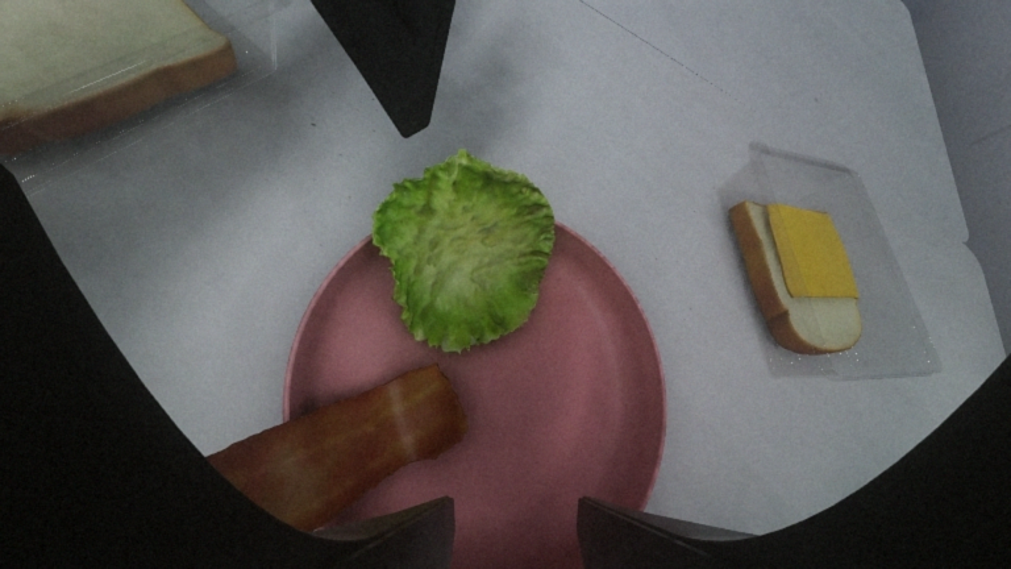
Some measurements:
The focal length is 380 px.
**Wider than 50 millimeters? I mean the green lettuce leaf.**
yes

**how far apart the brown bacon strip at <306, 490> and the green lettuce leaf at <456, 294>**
around 121 millimeters

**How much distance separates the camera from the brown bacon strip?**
around 152 millimeters

